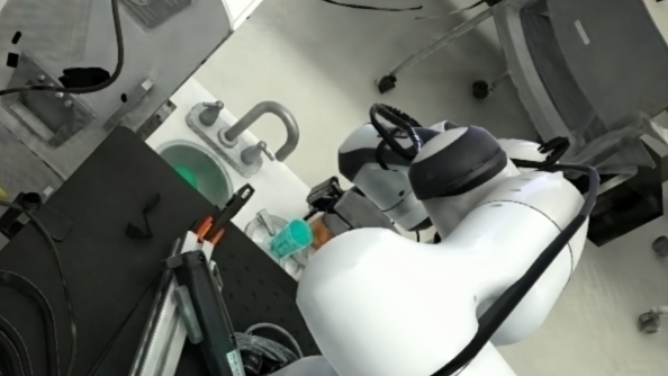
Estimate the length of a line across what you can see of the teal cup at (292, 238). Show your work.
True span ~ 7.7 cm
Opposite edges: (273, 256), (307, 226)
Span in pixels = sqrt((307 - 273)**2 + (256 - 226)**2) = 45 px
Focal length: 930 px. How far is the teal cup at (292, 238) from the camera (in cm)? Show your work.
Distance = focal length * true span / span in pixels = 930 * 7.7 / 45 = 159.1 cm
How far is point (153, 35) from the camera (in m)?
1.236
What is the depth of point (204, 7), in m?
1.172
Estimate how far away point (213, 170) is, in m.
1.607
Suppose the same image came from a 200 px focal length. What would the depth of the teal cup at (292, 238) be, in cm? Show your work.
Distance = focal length * true span / span in pixels = 200 * 7.7 / 45 = 34.2 cm
